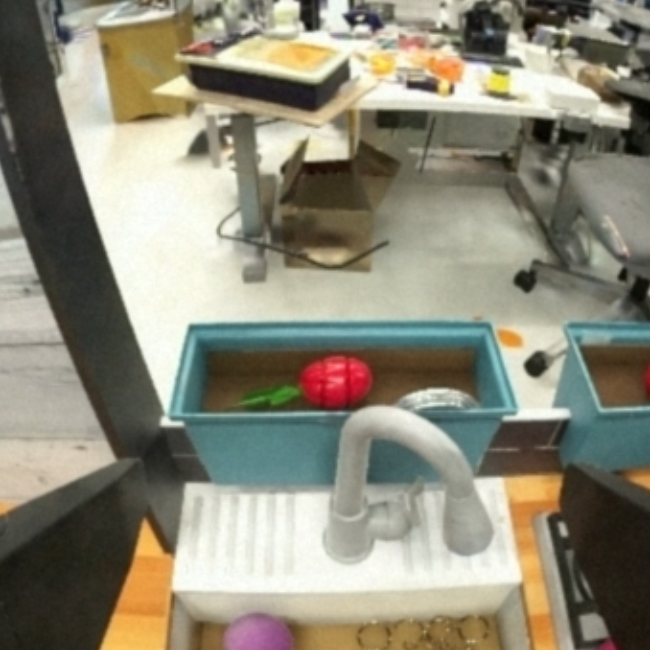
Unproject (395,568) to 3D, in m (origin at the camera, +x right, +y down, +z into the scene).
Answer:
(0.064, 0.220, 0.479)

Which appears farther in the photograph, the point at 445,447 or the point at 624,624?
the point at 445,447

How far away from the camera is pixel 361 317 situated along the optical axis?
1590mm

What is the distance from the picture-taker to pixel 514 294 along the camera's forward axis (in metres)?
1.67

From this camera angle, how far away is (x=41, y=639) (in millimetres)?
64

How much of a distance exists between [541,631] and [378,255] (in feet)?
4.81

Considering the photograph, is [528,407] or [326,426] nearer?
[326,426]

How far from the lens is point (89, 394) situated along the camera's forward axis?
34.4cm

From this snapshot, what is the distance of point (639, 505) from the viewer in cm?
8.0

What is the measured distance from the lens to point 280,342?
479 millimetres

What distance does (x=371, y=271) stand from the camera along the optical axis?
1747 mm

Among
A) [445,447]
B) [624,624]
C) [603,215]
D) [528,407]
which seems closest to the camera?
[624,624]

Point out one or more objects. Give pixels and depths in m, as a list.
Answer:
- red toy vegetable (323, 386): 0.446 m
- teal planter box (585, 440): 0.444 m
- grey faucet spout (470, 539): 0.349 m

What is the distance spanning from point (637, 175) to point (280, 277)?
1057 mm

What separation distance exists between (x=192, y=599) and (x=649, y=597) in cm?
50.6

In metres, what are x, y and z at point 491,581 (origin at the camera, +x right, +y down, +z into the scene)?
(0.153, 0.233, 0.465)

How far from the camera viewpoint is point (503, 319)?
5.196 feet

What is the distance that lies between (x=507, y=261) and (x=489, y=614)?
143.0cm
